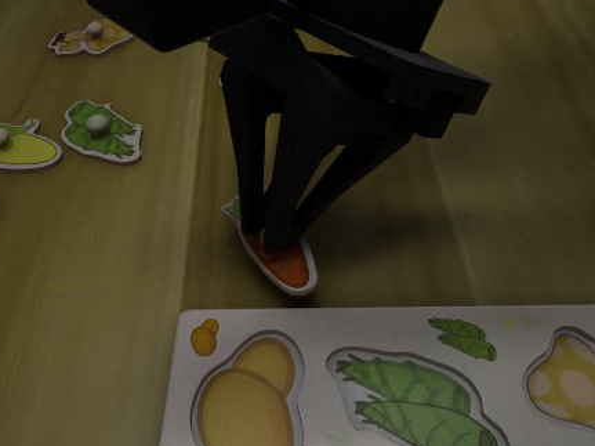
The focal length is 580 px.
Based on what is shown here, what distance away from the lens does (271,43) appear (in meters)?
0.219

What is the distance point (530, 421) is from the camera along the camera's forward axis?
23.2 cm

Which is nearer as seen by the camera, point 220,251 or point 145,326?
point 145,326

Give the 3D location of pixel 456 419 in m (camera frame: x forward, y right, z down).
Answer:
(0.237, 0.063, 0.079)

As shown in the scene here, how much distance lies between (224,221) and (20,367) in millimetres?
124

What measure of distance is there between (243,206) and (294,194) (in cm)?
3.3

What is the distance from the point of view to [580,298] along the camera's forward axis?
0.917 ft

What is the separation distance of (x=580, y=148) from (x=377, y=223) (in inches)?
5.28

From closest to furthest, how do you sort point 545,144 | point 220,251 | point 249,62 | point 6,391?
point 249,62 < point 6,391 < point 220,251 < point 545,144

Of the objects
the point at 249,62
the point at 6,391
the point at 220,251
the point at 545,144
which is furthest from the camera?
the point at 545,144

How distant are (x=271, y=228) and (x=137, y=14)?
0.119 meters

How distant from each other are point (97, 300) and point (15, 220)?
0.081 metres

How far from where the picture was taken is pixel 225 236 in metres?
0.310

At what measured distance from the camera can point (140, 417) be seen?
242mm

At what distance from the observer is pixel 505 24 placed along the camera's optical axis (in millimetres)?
446

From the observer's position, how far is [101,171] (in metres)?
0.347

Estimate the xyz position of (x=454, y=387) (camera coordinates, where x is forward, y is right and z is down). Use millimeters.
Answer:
(246, 65, 68)

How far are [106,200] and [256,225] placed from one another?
0.357ft

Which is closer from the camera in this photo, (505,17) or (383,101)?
(383,101)

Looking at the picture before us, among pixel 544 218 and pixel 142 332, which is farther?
pixel 544 218

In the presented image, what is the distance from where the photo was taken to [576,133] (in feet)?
1.181

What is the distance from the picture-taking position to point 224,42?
23.1cm

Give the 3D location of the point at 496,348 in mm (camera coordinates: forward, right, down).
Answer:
(254, 85, 54)
